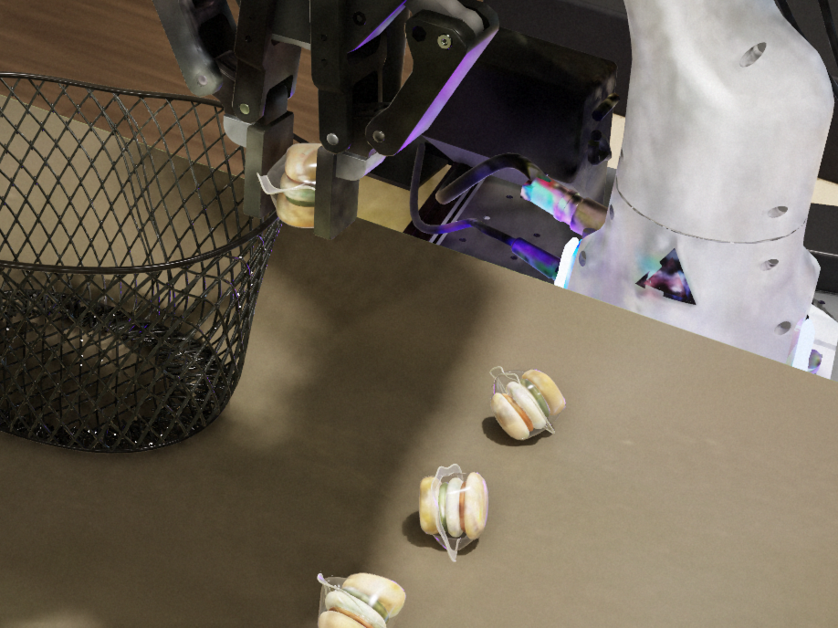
The packaged hamburger at column 449, row 505: how wide in inches? Answer in a sentence. My estimate is 1.3 inches.
How wide is the hamburger toy at column 537, row 396, so I know how far to open the claw in inches? Tell me briefly. Looks like 1.4 inches.
In the actual world, the black mesh basket at column 255, row 285 is how far from the hamburger toy at column 537, row 396 in inches? Tell me briefly. Somewhere around 5.3 inches.
